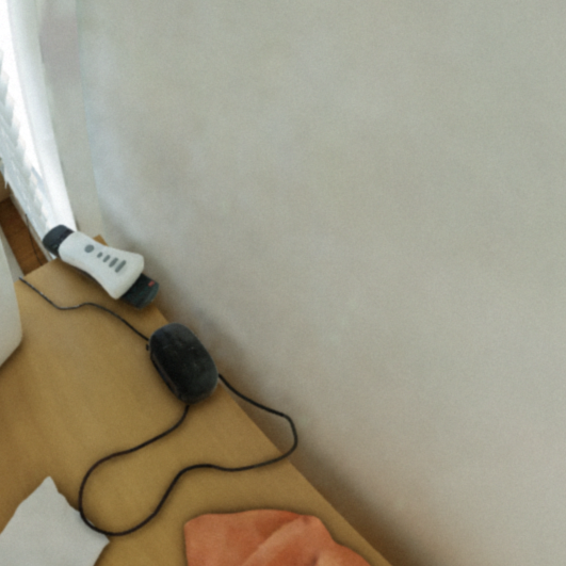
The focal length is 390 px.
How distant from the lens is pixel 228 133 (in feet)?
0.933

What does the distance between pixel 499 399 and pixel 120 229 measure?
564mm

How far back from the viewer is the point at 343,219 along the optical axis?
25.0 centimetres

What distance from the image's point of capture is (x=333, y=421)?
1.318 feet

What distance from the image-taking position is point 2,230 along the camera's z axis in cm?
141.1

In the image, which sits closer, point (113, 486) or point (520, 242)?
point (520, 242)

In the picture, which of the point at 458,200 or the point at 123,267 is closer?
the point at 458,200

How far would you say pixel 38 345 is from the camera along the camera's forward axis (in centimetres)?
44.6

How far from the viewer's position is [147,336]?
0.493 m

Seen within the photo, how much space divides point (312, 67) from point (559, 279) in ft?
0.574

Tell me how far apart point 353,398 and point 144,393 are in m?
0.259

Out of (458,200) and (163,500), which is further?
(163,500)

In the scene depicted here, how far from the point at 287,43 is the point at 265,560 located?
449mm

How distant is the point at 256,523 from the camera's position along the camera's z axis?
0.368 m

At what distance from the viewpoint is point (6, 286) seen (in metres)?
0.354

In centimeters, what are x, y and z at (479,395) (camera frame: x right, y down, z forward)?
(13.5, 7.5, 23.5)

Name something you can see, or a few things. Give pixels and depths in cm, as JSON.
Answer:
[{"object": "white napkin", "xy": [22, 553], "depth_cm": 26.8}, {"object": "black rounded gadget", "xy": [191, 375], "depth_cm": 43.3}, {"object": "black remote", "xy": [141, 290], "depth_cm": 50.4}]

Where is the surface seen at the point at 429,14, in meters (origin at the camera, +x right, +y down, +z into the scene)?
(0.068, -0.124, 0.141)
